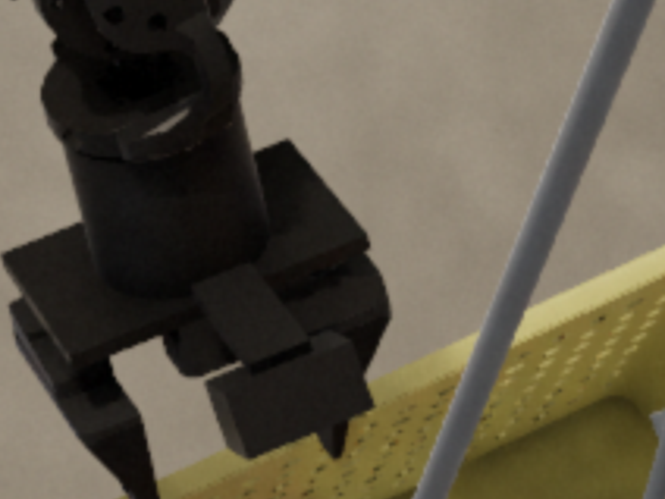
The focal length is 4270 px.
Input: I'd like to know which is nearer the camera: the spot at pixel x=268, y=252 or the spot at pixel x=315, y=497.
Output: The spot at pixel x=268, y=252.
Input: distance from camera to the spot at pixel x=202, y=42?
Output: 127 centimeters.
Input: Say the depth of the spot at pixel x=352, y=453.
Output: 156 centimeters.
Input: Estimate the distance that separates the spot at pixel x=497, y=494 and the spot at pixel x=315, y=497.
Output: 11 centimeters.
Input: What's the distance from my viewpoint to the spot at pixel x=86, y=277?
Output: 135 centimeters.
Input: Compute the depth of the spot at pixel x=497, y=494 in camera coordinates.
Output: 169 centimeters.
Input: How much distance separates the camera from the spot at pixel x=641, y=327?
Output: 161 centimeters.
